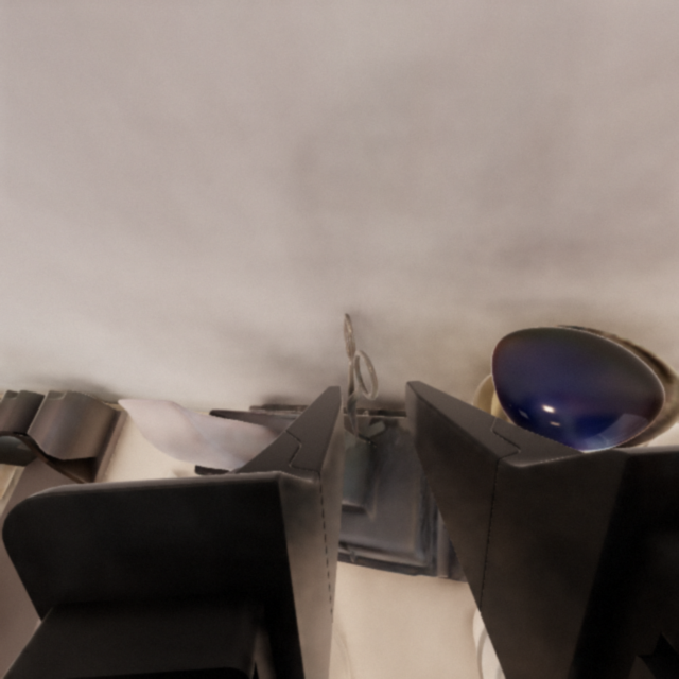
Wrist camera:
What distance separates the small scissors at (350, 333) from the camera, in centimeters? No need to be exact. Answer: 14 centimeters
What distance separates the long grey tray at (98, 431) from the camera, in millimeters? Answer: 332 millimeters
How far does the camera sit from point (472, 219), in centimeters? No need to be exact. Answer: 9 centimeters
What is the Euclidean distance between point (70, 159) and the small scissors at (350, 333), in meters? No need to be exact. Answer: 0.10 meters
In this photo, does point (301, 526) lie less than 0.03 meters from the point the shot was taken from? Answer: no
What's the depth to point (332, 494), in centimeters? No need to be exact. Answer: 7 centimeters
